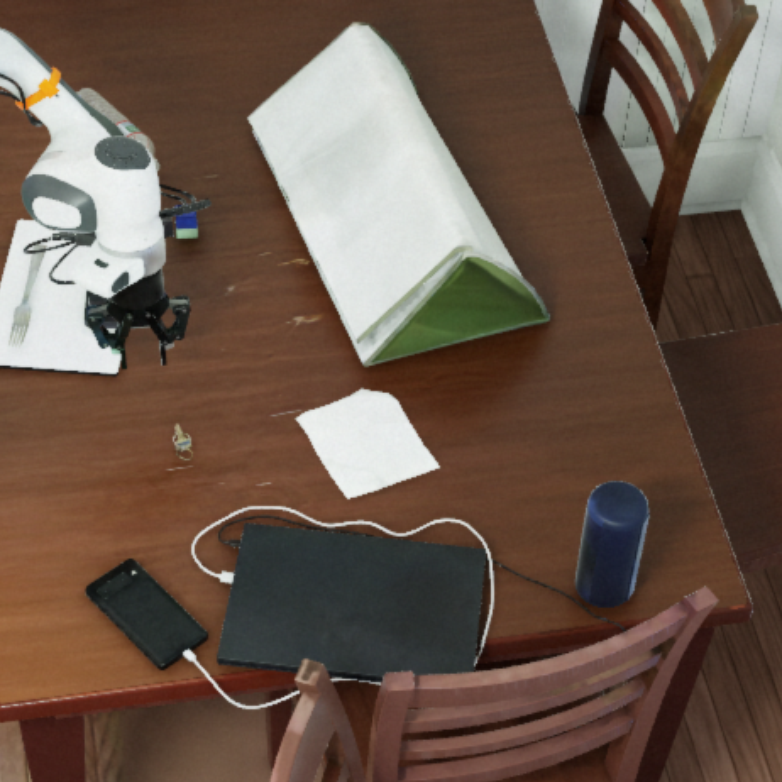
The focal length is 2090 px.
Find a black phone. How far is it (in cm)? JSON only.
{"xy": [151, 620], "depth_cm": 270.4}
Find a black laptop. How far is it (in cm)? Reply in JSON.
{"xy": [408, 625], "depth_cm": 269.7}
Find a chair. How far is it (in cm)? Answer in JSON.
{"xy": [777, 476], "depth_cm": 332.6}
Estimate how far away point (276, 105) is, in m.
3.278
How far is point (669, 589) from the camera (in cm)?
278.0
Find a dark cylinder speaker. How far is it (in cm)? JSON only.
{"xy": [605, 578], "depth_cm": 270.3}
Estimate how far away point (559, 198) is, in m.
3.272
